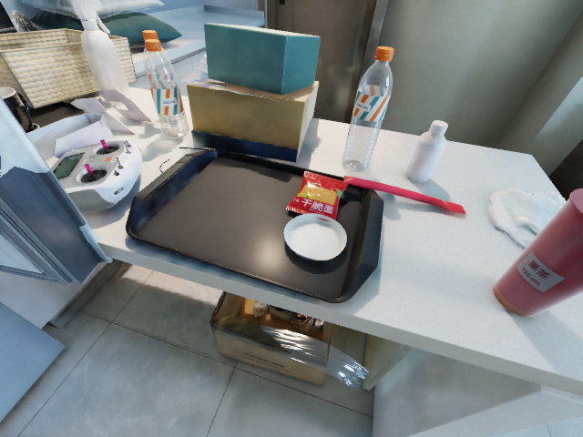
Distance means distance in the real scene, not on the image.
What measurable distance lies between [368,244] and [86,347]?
128.5cm

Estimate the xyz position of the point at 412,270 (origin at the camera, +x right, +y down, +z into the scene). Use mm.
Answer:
(194, 84, 417)

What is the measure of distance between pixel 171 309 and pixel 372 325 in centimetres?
112.8

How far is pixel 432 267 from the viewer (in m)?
0.425

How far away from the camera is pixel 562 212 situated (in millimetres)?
294

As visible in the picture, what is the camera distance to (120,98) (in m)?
0.706

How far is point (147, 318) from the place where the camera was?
1.183m

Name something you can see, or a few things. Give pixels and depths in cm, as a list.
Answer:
- water bottle (154, 66): 55.9 cm
- long red packet (400, 193): 51.9 cm
- gold carton (279, 126): 58.3 cm

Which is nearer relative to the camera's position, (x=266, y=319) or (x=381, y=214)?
(x=381, y=214)

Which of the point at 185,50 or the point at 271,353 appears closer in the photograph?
the point at 271,353

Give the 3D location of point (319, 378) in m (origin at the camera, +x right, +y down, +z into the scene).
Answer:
(0.102, 0.587, 0.951)

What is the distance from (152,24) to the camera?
122.6 centimetres

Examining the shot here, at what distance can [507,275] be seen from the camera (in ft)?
1.209

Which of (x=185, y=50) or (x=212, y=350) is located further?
(x=185, y=50)

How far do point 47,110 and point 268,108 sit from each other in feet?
2.193

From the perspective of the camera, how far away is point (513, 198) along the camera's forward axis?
0.546 metres

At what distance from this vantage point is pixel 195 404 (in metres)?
0.964

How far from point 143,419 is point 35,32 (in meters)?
1.359
